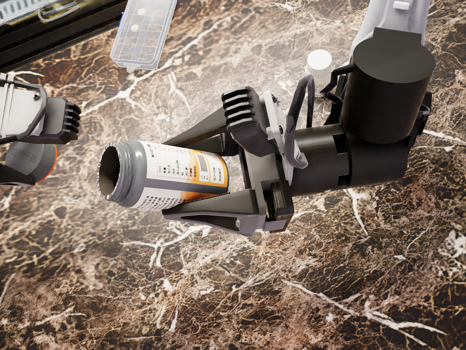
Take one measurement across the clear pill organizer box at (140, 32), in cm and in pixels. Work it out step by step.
Actual span ≈ 6.8 cm
Opposite edges: (118, 26), (165, 40)
Apparent span = √((165 - 118)² + (40 - 26)²) = 49 px
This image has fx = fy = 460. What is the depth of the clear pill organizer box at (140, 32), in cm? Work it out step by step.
Distance = focal length · actual span / apparent span = 460 · 6.8 / 49 = 63.8 cm
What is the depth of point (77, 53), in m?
0.66
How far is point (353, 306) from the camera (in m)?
0.49
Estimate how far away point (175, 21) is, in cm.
65.7
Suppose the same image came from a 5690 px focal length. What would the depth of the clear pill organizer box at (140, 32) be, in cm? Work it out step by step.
Distance = focal length · actual span / apparent span = 5690 · 6.8 / 49 = 789.6 cm
